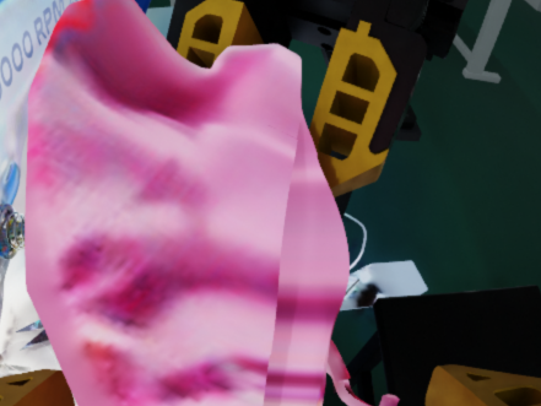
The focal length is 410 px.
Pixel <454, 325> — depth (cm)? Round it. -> Approx. 61 centimeters.
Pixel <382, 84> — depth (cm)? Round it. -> Approx. 12 centimeters.
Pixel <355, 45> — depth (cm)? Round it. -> Approx. 12 centimeters.
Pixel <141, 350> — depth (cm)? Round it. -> Approx. 6 centimeters.
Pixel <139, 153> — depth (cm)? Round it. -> Approx. 7 centimeters.
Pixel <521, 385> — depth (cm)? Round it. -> Approx. 7 centimeters.
